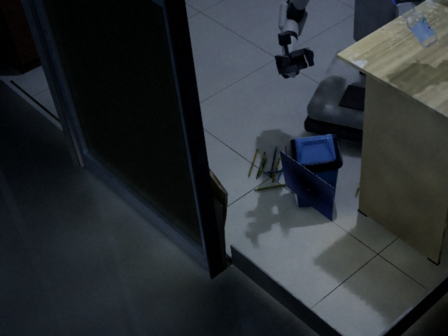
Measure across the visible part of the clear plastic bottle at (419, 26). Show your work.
True size: about 15.7 cm
Endpoints: (405, 2), (431, 45)
Apparent size = sqrt((431 - 405)^2 + (45 - 2)^2) = 50 px
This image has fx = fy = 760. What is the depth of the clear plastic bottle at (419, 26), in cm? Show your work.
Distance = focal length * true size / apparent size = 760 * 15.7 / 50 = 238.6 cm
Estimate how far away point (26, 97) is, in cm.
357.7
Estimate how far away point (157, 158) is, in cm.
267.1
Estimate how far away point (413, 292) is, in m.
2.778
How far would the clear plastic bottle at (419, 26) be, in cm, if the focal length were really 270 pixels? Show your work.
Distance = focal length * true size / apparent size = 270 * 15.7 / 50 = 84.8 cm
